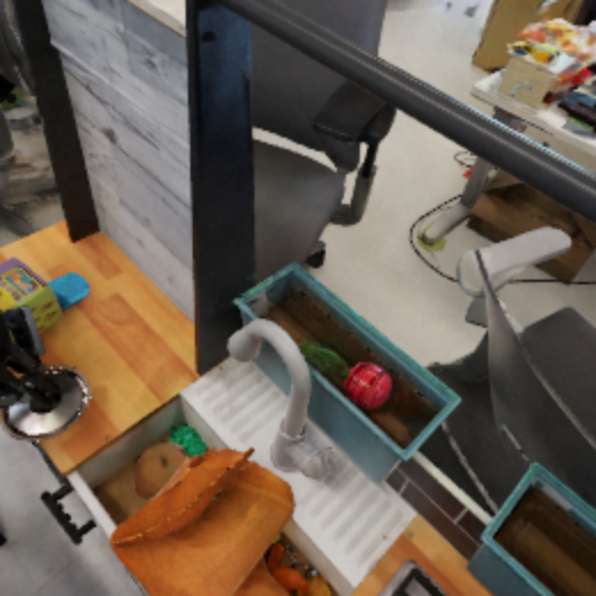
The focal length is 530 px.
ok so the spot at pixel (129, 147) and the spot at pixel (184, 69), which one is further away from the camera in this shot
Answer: the spot at pixel (129, 147)
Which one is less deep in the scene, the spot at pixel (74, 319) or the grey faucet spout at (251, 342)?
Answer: the grey faucet spout at (251, 342)
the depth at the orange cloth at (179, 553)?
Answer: 0.584 m
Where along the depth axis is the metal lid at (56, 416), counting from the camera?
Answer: 0.637 m
